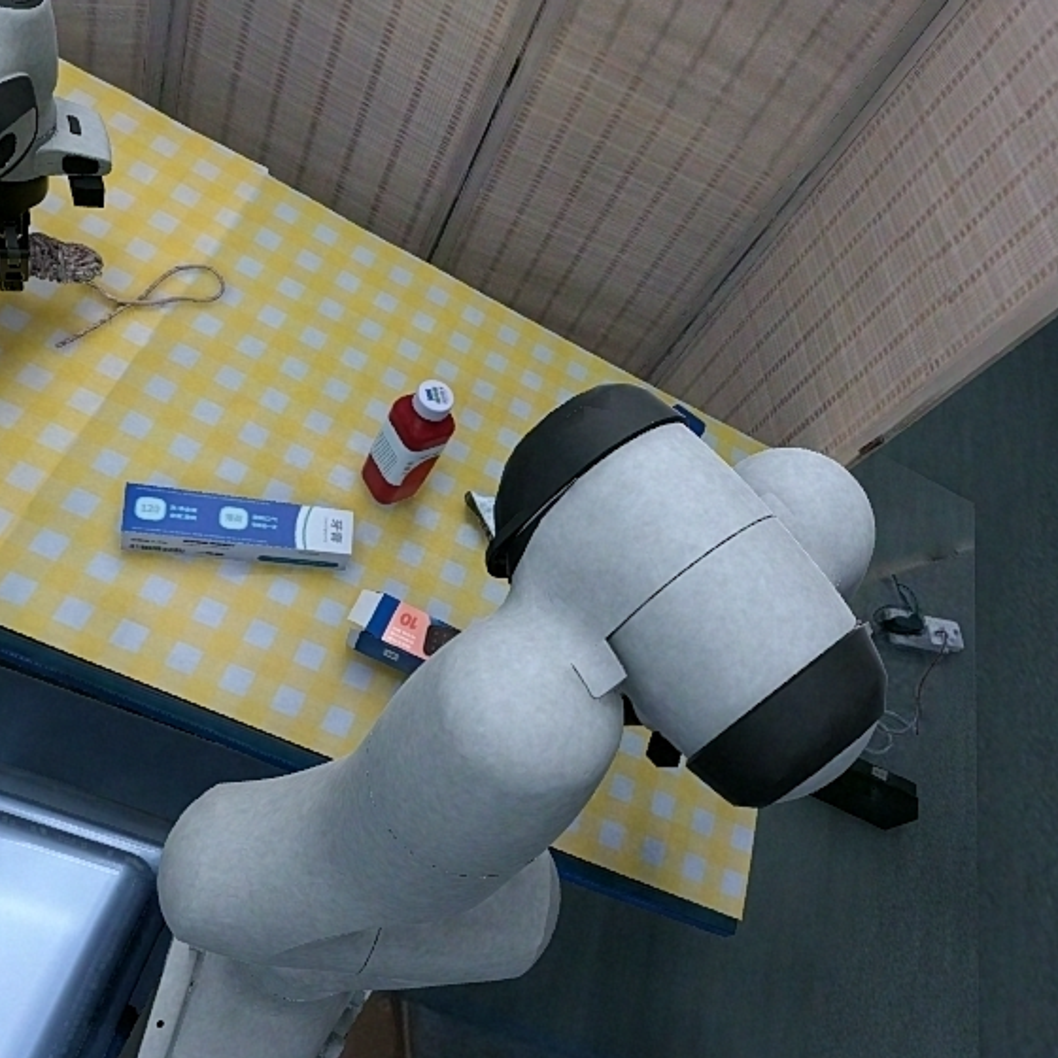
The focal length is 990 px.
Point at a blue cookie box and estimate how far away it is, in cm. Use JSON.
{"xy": [420, 637], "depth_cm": 103.8}
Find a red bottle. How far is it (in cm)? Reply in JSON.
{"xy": [393, 446], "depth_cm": 109.8}
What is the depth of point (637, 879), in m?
1.11
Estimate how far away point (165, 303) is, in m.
1.17
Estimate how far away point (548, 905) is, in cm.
64.8
